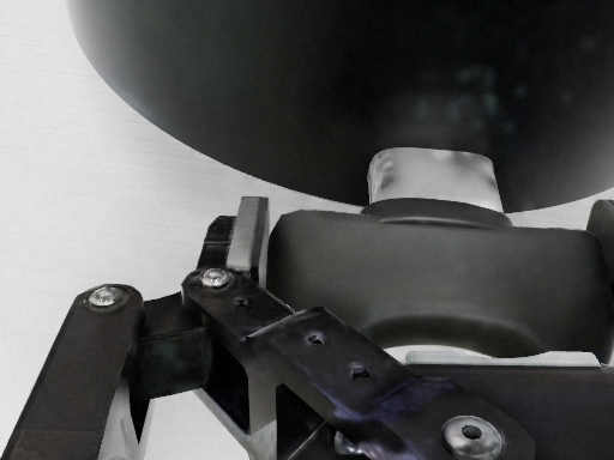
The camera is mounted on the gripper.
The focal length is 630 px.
Input: What distance separates pixel (x=133, y=289) from the camera? (in cm)
Output: 11.0
Input: If you stretched a string from pixel (x=148, y=274) straight to pixel (x=23, y=445), how long would it be? (in cm)
Output: 18.8
Input: In this image, is pixel (x=148, y=274) over 16 cm away from the camera?
Output: Yes.
